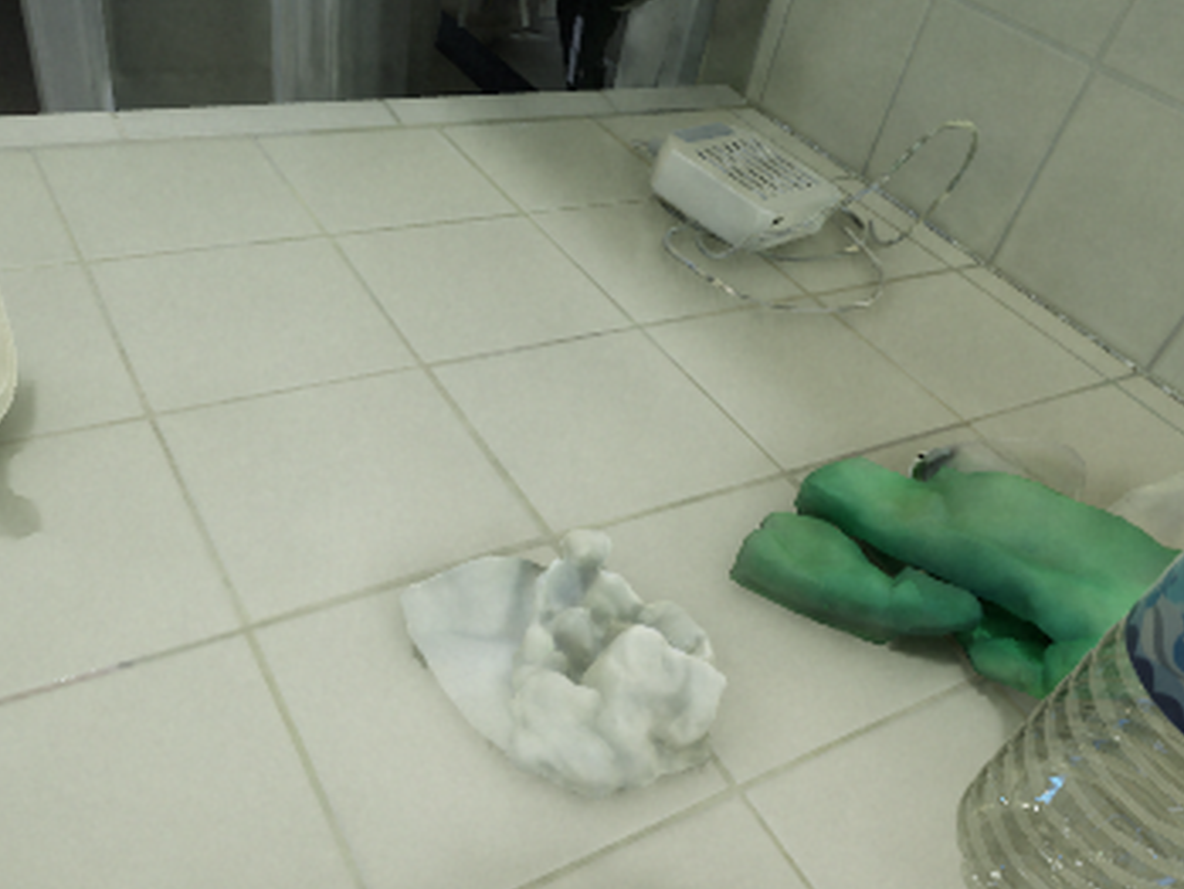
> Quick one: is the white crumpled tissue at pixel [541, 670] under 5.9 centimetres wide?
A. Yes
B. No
B
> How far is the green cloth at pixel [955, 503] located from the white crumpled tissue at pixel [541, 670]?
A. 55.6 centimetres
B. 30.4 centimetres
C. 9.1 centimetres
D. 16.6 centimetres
D
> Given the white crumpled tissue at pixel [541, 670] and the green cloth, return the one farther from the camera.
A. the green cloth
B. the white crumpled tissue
A
